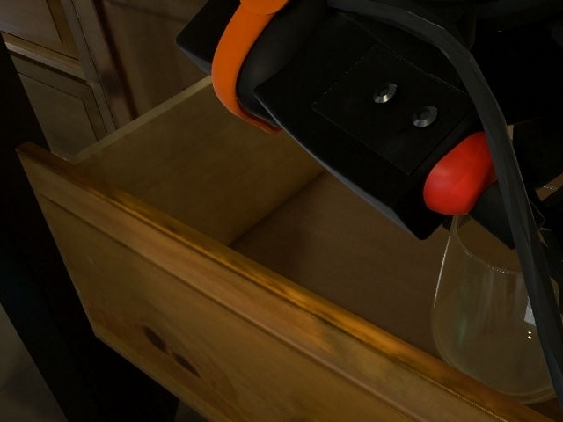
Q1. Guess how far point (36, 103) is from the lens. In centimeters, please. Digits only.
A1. 120.7

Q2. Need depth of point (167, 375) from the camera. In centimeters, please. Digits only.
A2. 51.7

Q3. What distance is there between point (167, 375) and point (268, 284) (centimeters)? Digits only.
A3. 18.9

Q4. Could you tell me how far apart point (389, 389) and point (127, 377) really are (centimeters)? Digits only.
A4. 48.4

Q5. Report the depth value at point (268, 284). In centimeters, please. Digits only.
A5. 36.2

